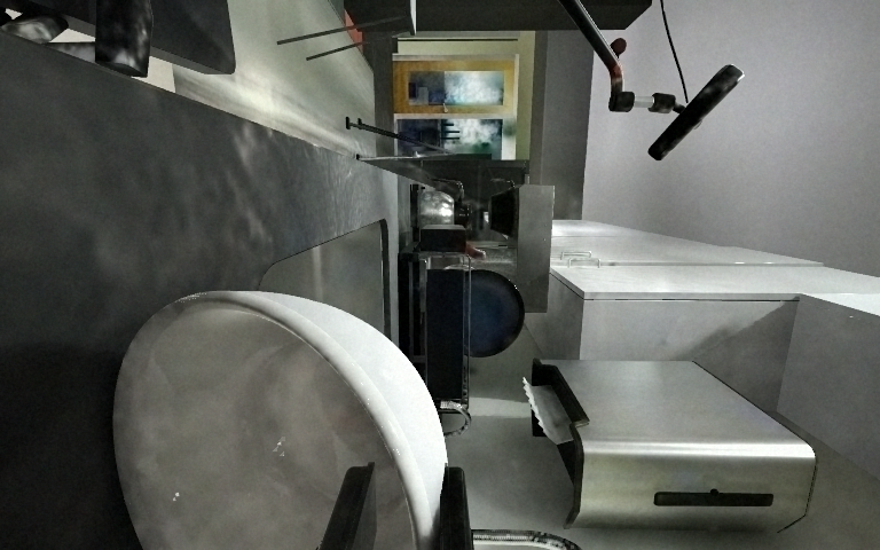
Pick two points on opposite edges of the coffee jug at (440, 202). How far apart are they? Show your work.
Physical size ≈ 14.5 cm
Edge pixels: (420, 202), (461, 202)
Apparent size = 461 − 420 = 41 px
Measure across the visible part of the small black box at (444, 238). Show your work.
Physical size ≈ 10.3 cm
Edge pixels: (420, 238), (466, 238)
Apparent size = 466 − 420 = 46 px
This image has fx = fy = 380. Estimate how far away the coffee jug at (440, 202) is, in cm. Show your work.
Depth = focal length × physical size / apparent size = 380 × 14.5 / 41 = 134.4 cm
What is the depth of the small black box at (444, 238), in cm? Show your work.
Depth = focal length × physical size / apparent size = 380 × 10.3 / 46 = 85.1 cm
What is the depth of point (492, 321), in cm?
92.8
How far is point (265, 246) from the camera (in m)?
0.240
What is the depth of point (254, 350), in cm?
15.4
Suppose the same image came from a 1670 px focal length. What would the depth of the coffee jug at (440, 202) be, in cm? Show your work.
Depth = focal length × physical size / apparent size = 1670 × 14.5 / 41 = 590.6 cm
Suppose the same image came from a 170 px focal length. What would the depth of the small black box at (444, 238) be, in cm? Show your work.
Depth = focal length × physical size / apparent size = 170 × 10.3 / 46 = 38.1 cm
